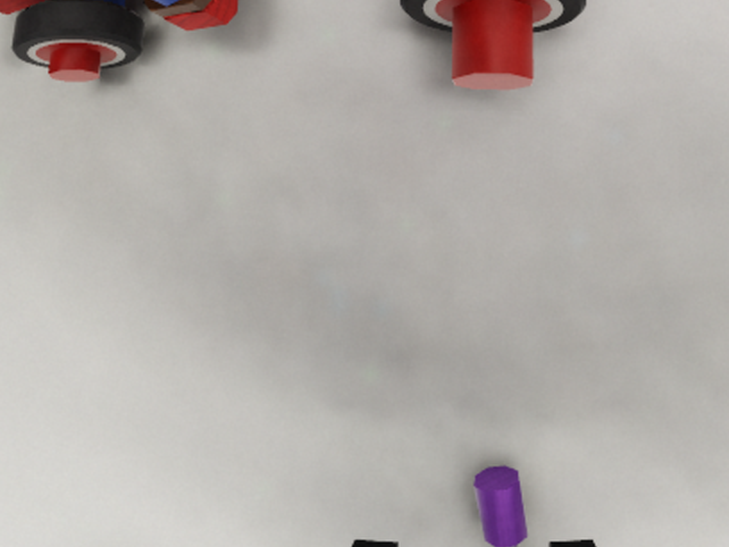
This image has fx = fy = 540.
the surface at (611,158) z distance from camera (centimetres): 14.2
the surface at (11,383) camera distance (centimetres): 22.2
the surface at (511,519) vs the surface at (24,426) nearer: surface at (511,519)
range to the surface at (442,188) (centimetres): 15.7
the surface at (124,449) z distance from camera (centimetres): 20.5
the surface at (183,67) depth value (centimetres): 17.4
